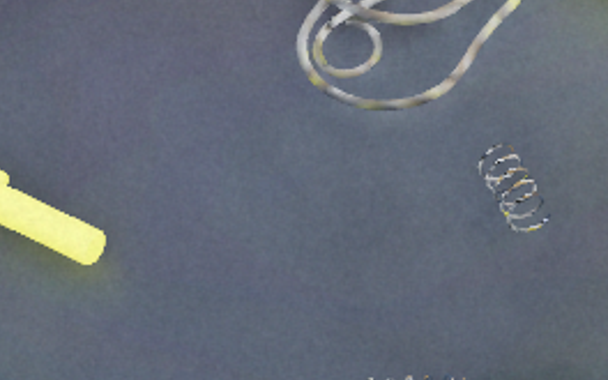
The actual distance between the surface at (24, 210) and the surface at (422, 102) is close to 8 centimetres.
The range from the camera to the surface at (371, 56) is 51 centimetres.
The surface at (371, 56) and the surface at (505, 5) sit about 3 centimetres from each other.
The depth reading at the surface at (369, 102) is 50 centimetres.
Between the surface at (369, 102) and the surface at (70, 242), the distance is 6 centimetres.
